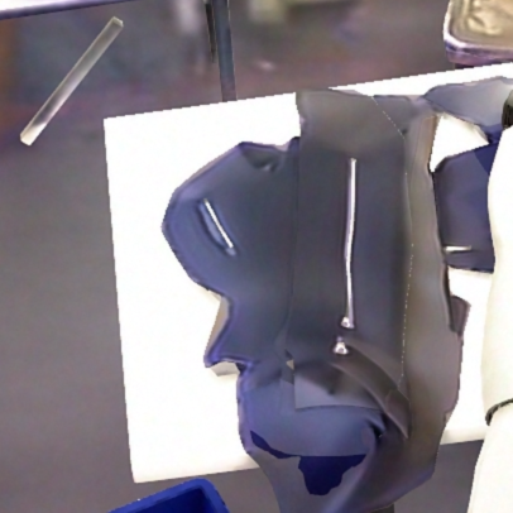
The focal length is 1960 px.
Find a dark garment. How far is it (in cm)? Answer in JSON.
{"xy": [358, 254], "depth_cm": 235.3}
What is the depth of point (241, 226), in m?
2.412
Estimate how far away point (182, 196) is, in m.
2.470
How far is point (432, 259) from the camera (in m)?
2.354
